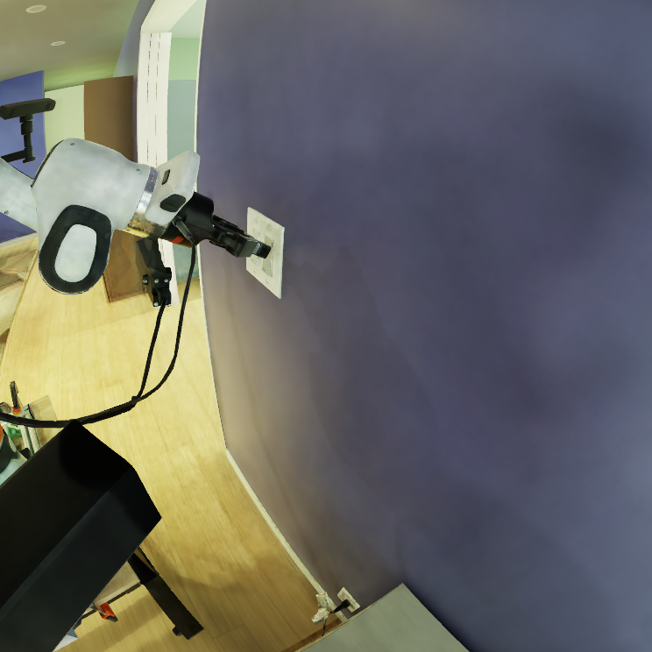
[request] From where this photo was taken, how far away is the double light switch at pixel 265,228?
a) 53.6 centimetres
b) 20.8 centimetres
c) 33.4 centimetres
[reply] a)
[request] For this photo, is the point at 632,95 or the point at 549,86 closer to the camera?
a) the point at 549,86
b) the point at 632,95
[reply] b)
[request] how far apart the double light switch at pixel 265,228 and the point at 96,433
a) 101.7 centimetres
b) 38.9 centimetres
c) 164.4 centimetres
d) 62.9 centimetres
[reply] c)
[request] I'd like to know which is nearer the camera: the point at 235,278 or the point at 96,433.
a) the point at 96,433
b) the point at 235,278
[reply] b)
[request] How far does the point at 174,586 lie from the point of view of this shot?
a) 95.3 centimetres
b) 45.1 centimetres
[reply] a)
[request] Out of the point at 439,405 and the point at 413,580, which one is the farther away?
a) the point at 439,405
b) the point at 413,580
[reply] b)
